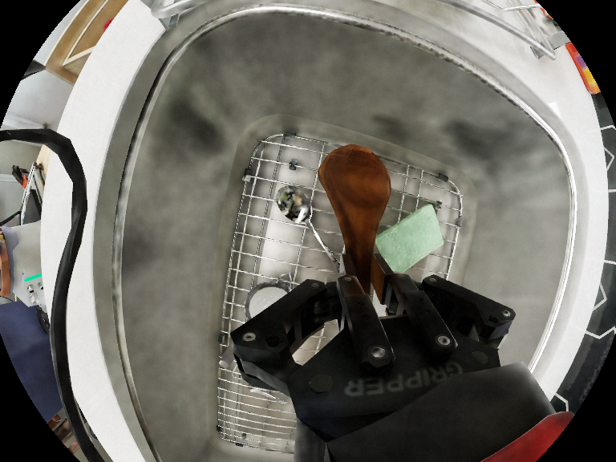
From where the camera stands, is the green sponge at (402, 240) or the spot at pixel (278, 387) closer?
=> The spot at pixel (278, 387)
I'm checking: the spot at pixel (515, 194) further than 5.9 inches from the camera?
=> Yes
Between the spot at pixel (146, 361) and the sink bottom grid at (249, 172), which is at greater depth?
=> The sink bottom grid at (249, 172)
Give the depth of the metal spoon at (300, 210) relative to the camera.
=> Around 12.0 inches
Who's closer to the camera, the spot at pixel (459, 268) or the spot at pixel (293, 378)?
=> The spot at pixel (293, 378)
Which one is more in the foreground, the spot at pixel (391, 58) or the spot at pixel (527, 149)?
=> The spot at pixel (391, 58)
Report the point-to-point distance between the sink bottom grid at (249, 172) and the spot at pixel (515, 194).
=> Around 15.1 inches
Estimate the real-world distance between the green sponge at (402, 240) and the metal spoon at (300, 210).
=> Around 6.0 inches
